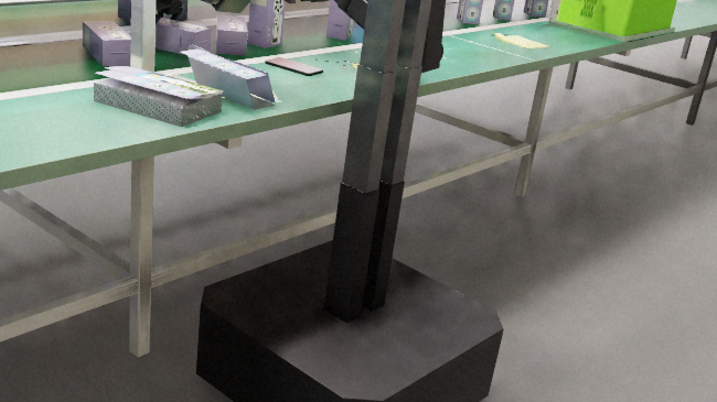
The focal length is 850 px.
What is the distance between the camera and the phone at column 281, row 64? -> approx. 2.23 m
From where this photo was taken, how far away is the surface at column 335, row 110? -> approx. 2.01 m
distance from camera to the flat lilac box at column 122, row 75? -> approx. 1.80 m
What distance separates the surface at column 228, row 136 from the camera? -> approx. 1.77 m
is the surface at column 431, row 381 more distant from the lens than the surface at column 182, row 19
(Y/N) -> N
